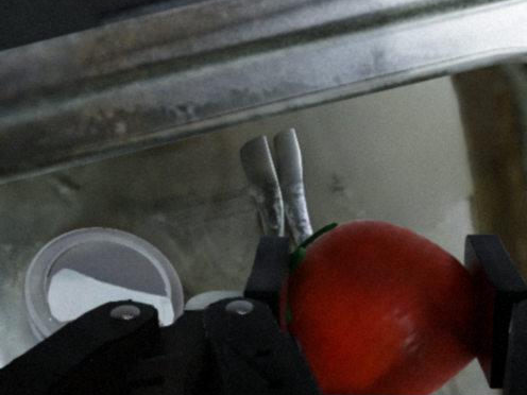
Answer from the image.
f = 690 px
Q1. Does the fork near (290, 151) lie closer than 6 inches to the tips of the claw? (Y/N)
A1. N

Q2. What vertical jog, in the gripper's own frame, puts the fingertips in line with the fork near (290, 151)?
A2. down: 0.6 inches

